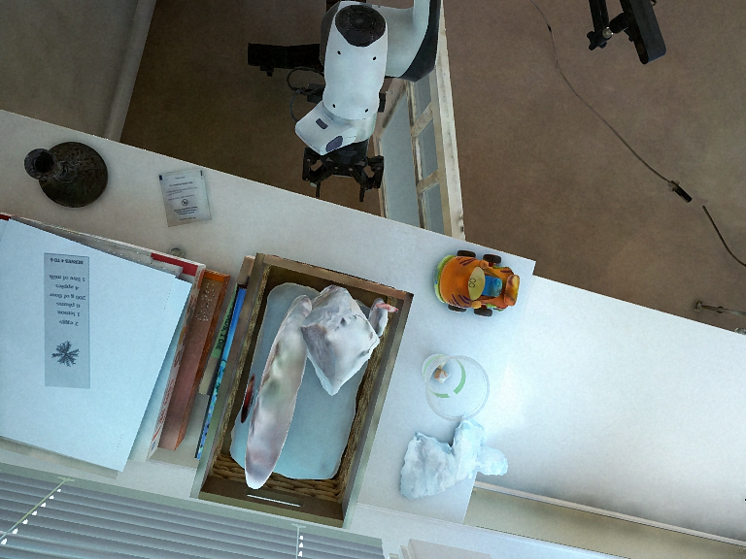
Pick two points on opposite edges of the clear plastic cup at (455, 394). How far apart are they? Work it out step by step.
True size ≈ 9.2 cm
Endpoints: (455, 355), (455, 420)
Size in the image = 420 − 355 = 65 px
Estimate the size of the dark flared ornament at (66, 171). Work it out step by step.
True size ≈ 9.4 cm
Endpoints: (45, 194), (91, 147)
Size in the image = √((91 − 45)² + (194 − 147)²) = 66 px
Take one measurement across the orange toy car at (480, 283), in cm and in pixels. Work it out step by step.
True size ≈ 12.8 cm
Endpoints: (434, 276), (518, 290)
Size in the image = √((518 − 434)² + (290 − 276)²) = 85 px
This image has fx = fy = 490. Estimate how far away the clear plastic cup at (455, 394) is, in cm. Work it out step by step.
Depth = focal length × true size ÷ size in the image = 490 × 9.2 ÷ 65 = 69.4 cm
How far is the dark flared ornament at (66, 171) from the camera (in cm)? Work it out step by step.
Depth = focal length × true size ÷ size in the image = 490 × 9.4 ÷ 66 = 69.8 cm
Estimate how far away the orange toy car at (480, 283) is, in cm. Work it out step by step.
Depth = focal length × true size ÷ size in the image = 490 × 12.8 ÷ 85 = 73.8 cm
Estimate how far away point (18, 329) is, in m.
0.61
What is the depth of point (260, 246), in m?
0.75
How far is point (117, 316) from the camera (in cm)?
62.0
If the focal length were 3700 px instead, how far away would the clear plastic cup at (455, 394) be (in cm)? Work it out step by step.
Depth = focal length × true size ÷ size in the image = 3700 × 9.2 ÷ 65 = 523.7 cm
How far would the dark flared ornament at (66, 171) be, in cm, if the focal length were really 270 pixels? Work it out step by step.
Depth = focal length × true size ÷ size in the image = 270 × 9.4 ÷ 66 = 38.5 cm
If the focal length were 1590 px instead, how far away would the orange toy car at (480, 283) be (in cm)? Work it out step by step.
Depth = focal length × true size ÷ size in the image = 1590 × 12.8 ÷ 85 = 239.4 cm
